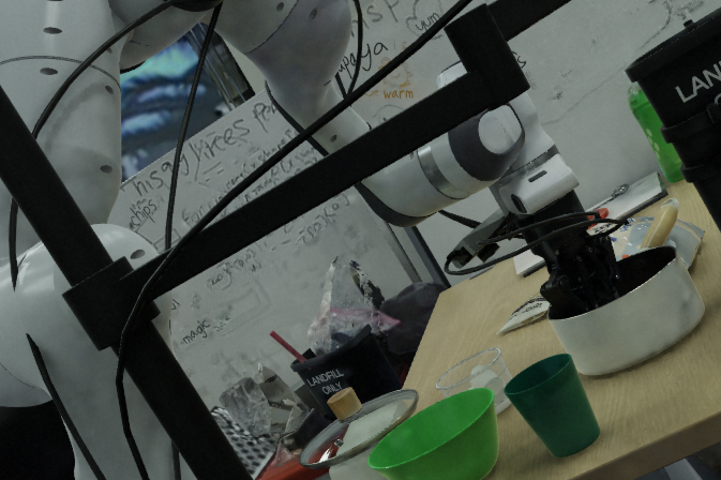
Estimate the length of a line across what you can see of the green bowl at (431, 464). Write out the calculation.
Actual span: about 12.9 cm
Opposite edges: (387, 478), (496, 424)
Apparent span = sqrt((496 - 387)^2 + (478 - 424)^2) = 122 px
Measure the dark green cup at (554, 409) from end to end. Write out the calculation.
Actual span: about 10.6 cm
Opposite edges: (532, 364), (577, 453)
Apparent span = sqrt((577 - 532)^2 + (453 - 364)^2) = 100 px
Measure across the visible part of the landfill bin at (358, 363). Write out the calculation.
Actual span: about 21.6 cm
Opposite edges: (299, 375), (379, 314)
Apparent span = sqrt((379 - 299)^2 + (375 - 314)^2) = 101 px
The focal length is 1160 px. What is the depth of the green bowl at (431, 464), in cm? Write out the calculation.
Depth = focal length * actual span / apparent span = 1160 * 12.9 / 122 = 122.7 cm
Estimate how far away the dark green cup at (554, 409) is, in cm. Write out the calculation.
Depth = focal length * actual span / apparent span = 1160 * 10.6 / 100 = 123.0 cm
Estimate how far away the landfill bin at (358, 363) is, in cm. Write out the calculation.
Depth = focal length * actual span / apparent span = 1160 * 21.6 / 101 = 248.1 cm
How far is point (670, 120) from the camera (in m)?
1.21
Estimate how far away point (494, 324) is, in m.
1.81
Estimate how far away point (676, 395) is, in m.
1.15
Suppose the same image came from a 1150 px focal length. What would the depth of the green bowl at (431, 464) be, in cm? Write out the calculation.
Depth = focal length * actual span / apparent span = 1150 * 12.9 / 122 = 121.6 cm
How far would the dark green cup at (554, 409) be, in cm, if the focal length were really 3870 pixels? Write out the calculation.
Depth = focal length * actual span / apparent span = 3870 * 10.6 / 100 = 410.2 cm
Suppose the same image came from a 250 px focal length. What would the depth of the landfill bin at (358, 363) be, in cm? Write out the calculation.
Depth = focal length * actual span / apparent span = 250 * 21.6 / 101 = 53.5 cm
